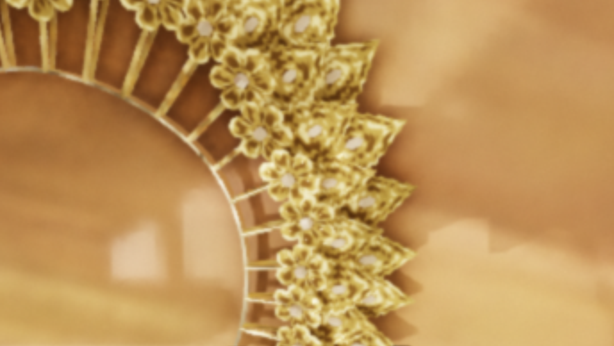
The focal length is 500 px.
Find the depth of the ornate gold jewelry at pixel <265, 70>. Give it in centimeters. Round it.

Approx. 21 cm

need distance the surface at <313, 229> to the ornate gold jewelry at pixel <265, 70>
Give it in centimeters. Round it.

Approx. 7 cm

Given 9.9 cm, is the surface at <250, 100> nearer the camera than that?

Nope

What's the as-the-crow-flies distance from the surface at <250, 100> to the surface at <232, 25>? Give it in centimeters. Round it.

Approx. 3 cm

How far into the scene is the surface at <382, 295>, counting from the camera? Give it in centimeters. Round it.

Approx. 22 cm

